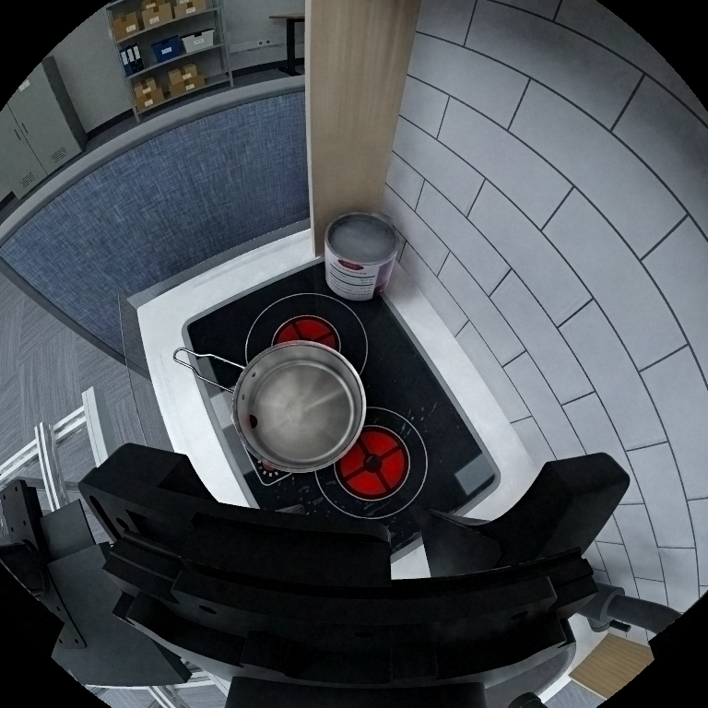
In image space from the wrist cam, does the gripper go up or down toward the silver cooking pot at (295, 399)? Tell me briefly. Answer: Move the hand up.
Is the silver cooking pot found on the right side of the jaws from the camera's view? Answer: no
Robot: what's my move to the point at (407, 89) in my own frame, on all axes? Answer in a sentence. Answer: It's 31 mm to the right, 263 mm up and 103 mm forward.
